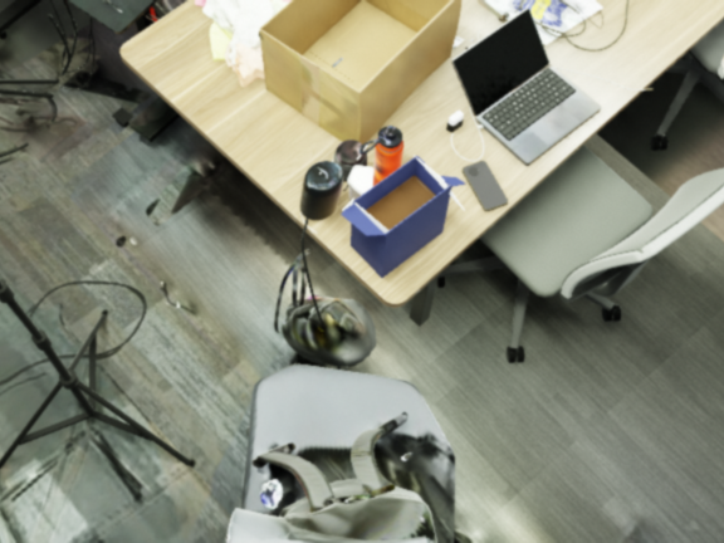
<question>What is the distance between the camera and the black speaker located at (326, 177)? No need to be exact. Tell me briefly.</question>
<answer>236 cm from the camera.</answer>
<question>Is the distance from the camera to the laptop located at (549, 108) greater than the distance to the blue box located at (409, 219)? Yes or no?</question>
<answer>yes</answer>
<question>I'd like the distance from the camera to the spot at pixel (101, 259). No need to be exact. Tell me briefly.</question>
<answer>319 cm or so.</answer>
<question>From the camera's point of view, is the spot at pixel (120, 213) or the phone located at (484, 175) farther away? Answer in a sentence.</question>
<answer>The farther one is the spot at pixel (120, 213).</answer>
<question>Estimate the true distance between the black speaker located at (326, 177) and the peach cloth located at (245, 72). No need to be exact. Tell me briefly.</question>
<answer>Roughly 52 cm.</answer>
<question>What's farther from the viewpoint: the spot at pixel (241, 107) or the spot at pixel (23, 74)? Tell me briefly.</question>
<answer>The spot at pixel (23, 74), I'd say.</answer>
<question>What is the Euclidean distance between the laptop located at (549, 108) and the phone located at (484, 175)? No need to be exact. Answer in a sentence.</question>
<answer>That's roughly 31 cm.</answer>
